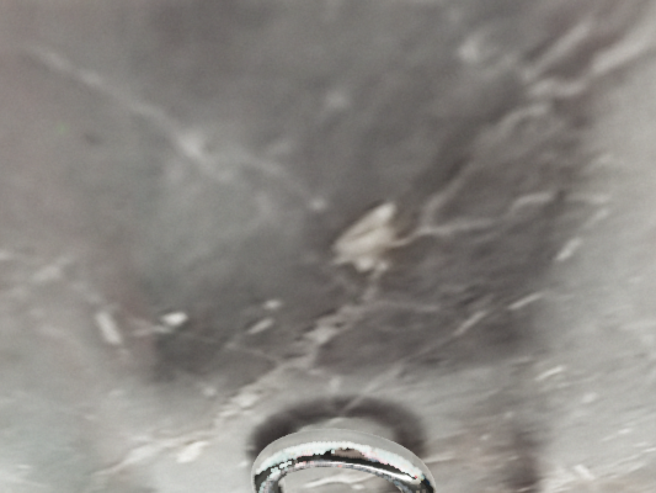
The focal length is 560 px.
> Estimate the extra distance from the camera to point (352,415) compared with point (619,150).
approximately 2.7 cm
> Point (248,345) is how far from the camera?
approximately 6.5 cm
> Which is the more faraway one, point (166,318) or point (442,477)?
point (442,477)
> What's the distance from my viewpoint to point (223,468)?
approximately 8.4 cm
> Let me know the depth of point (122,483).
approximately 8.7 cm
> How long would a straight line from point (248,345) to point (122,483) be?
approximately 4.0 cm
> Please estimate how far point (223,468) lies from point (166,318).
approximately 3.4 cm
